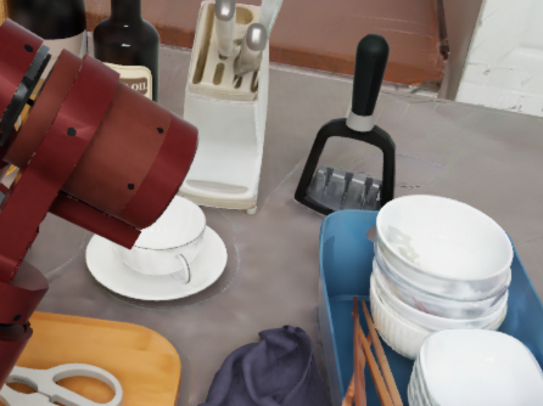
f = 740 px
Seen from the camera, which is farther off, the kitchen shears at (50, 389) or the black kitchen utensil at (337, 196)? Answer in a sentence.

Measured from the camera, the farther of the kitchen shears at (50, 389) and the black kitchen utensil at (337, 196) is the black kitchen utensil.

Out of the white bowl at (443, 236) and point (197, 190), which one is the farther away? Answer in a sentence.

Measured from the camera, the farther of the white bowl at (443, 236) and point (197, 190) is point (197, 190).

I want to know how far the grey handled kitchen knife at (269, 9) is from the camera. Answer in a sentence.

The grey handled kitchen knife at (269, 9) has a depth from the camera of 66.4 centimeters.

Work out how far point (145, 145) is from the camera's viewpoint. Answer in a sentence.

The estimated depth of point (145, 145) from the camera is 34.7 centimeters.

